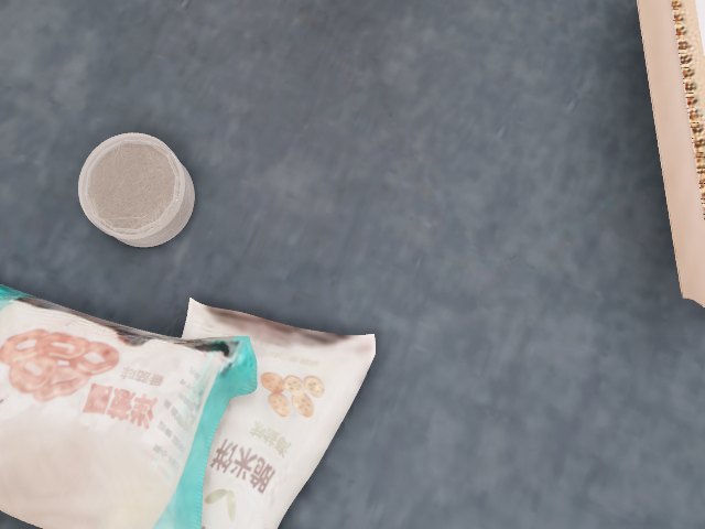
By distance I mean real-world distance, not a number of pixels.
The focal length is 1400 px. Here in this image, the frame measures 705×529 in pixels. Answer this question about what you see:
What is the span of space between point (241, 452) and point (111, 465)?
2.83 inches

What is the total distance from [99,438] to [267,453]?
0.092m

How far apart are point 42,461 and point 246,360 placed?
12.5cm

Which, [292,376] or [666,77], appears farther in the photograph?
[292,376]

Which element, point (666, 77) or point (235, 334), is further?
point (235, 334)

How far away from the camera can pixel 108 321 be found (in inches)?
32.25

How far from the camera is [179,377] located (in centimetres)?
77.7

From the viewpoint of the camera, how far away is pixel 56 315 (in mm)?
817

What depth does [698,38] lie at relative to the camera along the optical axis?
0.832 meters

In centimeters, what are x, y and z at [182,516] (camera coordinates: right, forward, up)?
(-9.1, 75.5, -13.5)

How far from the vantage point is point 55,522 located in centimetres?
78.1

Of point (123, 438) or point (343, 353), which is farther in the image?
point (343, 353)

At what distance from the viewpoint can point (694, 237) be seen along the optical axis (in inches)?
29.54

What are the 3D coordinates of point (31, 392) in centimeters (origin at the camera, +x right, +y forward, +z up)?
(-18.1, 79.1, -7.2)

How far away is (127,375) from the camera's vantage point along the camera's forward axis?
779mm

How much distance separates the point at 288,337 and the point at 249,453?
0.076 meters

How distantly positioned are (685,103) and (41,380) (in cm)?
40.5

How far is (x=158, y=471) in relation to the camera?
29.84 inches

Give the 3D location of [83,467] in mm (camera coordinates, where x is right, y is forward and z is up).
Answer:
(-147, 769, -111)

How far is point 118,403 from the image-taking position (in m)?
0.770

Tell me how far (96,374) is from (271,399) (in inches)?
3.89
